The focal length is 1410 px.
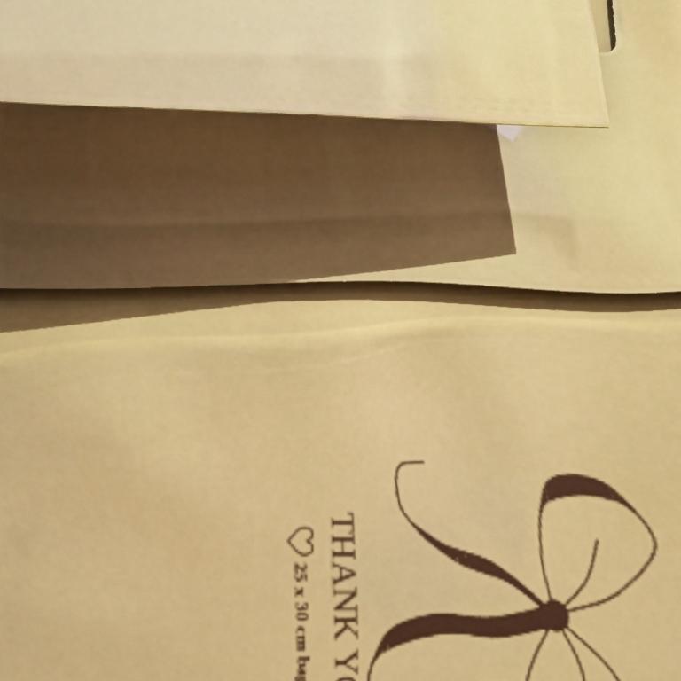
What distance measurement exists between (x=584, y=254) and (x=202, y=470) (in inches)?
5.68

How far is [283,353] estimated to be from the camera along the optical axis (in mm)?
455

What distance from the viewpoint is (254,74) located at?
0.412m

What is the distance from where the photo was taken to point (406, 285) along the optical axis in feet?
1.527

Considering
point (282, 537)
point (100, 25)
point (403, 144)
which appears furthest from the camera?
point (403, 144)

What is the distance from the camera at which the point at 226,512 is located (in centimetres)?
43.6

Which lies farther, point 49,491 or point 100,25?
point 49,491

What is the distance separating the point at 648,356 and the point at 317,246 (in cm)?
11.4

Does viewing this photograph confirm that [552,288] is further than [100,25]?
Yes

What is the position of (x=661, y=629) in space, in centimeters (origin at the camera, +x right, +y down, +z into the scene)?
(9.8, 8.9, 43.2)

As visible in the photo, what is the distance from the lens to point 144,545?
431mm

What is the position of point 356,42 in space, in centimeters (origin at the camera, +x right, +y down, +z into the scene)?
(0.5, -9.0, 42.4)

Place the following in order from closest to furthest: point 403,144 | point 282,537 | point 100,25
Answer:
point 100,25 < point 282,537 < point 403,144

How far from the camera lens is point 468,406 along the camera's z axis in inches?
17.82

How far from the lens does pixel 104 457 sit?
0.439m

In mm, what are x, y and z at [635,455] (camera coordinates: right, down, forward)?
(94, 37, 451)

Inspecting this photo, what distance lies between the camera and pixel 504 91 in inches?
16.91

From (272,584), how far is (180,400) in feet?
0.215

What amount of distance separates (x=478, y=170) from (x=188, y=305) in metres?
0.107

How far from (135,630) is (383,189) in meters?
0.164

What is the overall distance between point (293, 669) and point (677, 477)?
136mm

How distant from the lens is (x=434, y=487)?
44.3 cm

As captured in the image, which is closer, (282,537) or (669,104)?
(282,537)
